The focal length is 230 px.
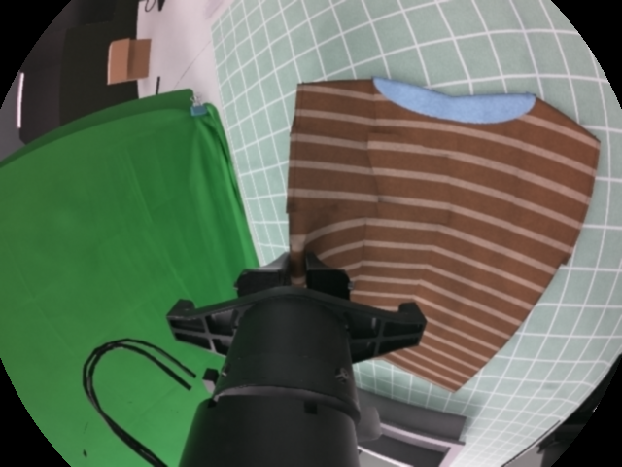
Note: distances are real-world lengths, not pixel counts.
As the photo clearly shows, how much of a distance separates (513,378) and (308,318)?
366mm

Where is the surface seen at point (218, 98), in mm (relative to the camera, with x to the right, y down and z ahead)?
(-185, -268, 379)

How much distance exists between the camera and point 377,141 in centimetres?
20.5

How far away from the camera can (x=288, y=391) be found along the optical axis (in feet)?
0.186

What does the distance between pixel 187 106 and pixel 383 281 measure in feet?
1.658

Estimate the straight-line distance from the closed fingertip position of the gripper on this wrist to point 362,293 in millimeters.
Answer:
121

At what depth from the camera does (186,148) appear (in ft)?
1.283

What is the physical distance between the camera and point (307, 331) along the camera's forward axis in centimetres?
8.1

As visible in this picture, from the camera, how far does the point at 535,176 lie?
0.132 m

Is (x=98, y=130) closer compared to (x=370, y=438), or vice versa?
(x=370, y=438)

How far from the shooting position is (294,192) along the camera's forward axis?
0.647 ft

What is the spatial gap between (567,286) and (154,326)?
0.623m

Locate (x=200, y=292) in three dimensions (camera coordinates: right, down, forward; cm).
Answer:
(-22.6, 12.0, 42.5)

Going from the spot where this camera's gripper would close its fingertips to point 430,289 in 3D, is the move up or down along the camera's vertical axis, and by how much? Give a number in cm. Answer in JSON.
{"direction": "down", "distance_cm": 4.0}

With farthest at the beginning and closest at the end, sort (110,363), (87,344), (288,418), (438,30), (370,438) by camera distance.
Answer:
(110,363) > (87,344) > (438,30) > (370,438) > (288,418)

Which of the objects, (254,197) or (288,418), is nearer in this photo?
(288,418)

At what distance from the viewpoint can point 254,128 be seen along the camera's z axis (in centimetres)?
34.7

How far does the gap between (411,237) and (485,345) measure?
18.9 cm

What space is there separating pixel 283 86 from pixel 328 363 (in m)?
0.329

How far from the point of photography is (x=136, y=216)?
0.324 meters

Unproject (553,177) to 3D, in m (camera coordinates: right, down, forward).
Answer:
(0.216, -0.050, 0.119)

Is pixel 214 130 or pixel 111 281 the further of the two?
pixel 214 130

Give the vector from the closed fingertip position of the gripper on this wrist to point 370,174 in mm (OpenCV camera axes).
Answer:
(68, -85, 17)

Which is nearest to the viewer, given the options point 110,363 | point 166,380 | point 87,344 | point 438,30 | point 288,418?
point 288,418

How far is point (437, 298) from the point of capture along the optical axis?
0.811 feet

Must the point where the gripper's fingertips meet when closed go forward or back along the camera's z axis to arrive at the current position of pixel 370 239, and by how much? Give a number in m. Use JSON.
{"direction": "forward", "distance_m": 0.038}

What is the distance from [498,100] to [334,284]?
21.2 cm
